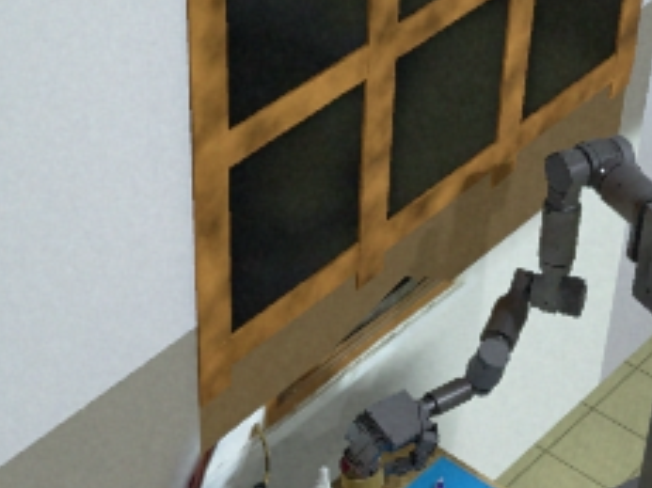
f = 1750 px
The picture puts point (x=503, y=26) at a depth of 3.52 meters.
From where the picture was taken, point (x=430, y=111) is about 3.44 meters away.
Point (x=292, y=215) is at a depth of 3.21 meters.
